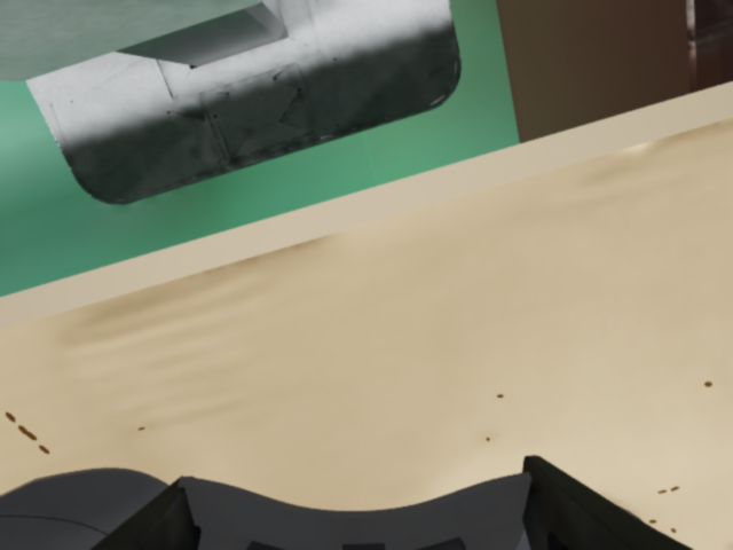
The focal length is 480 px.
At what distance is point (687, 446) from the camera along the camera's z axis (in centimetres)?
15.0

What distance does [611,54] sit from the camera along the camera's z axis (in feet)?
1.615

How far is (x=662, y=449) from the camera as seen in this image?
5.91 inches

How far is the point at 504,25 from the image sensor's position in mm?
767

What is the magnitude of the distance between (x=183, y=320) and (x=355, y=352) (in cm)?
4.7

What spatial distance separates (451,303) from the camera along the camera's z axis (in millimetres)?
129

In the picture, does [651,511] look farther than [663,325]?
Yes

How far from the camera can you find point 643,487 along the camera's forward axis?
155 millimetres

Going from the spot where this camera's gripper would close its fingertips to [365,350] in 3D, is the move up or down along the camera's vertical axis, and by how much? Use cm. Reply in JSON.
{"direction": "up", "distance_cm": 2.6}

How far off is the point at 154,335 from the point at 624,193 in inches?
5.00

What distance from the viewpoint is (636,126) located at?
126 mm

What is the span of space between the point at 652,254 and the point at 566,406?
4.9 centimetres

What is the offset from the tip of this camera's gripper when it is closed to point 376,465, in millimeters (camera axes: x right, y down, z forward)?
(4, 11, 42)

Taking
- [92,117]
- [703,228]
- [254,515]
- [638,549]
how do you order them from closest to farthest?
1. [638,549]
2. [254,515]
3. [703,228]
4. [92,117]

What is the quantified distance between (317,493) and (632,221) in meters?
0.120

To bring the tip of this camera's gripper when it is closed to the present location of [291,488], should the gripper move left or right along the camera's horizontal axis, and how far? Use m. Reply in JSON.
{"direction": "left", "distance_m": 0.022}

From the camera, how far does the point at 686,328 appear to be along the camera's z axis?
13.5 cm

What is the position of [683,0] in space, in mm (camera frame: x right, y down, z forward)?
(245, -212, 374)

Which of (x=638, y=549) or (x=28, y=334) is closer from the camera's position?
(x=638, y=549)

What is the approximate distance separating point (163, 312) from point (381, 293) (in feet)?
0.189

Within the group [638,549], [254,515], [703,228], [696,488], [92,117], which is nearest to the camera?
[638,549]

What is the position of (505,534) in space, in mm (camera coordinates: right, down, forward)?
(32, 60, 112)

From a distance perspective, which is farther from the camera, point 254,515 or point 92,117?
point 92,117

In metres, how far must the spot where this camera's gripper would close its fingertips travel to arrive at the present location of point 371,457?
0.042

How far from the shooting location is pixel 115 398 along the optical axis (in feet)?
0.446

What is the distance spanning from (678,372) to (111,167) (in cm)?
63.9

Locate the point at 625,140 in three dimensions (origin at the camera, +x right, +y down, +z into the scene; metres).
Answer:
(0.065, -0.034, 0.121)
